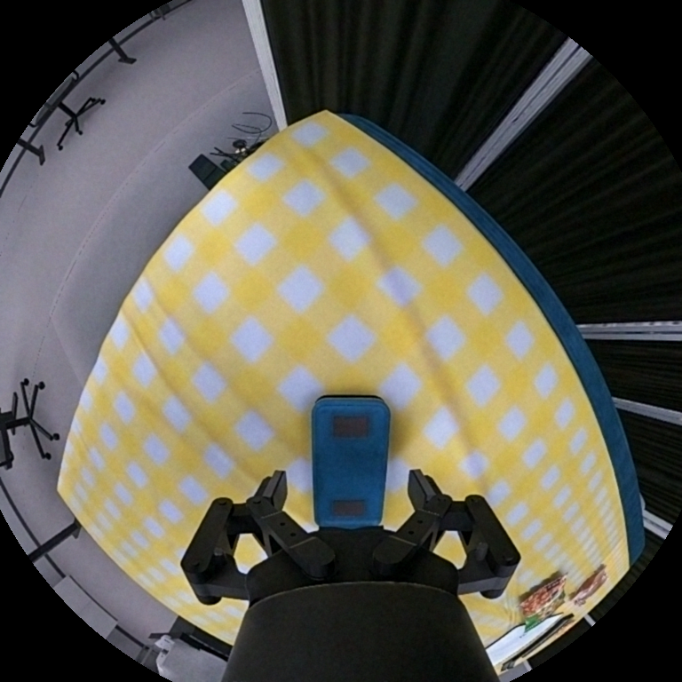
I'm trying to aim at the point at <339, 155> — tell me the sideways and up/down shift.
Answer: 0.6 centimeters left, then 26.4 centimeters up
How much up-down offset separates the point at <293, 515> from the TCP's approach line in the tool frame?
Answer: 5.9 centimeters down
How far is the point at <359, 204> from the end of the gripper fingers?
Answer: Approx. 21.2 centimeters
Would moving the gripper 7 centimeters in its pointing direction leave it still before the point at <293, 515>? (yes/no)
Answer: No
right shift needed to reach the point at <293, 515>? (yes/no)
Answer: No
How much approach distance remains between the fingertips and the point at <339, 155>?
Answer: Approx. 2.6 centimeters
